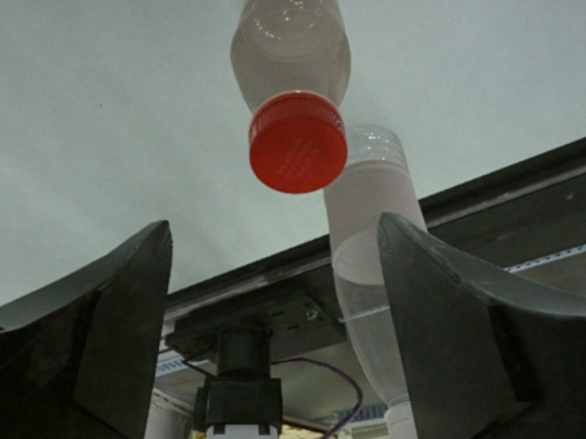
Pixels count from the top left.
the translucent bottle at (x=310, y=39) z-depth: 19.4 cm
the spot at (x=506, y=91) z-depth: 33.1 cm
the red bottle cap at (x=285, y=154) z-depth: 17.3 cm
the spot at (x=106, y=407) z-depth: 9.2 cm
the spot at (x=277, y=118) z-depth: 16.4 cm
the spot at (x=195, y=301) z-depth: 52.6 cm
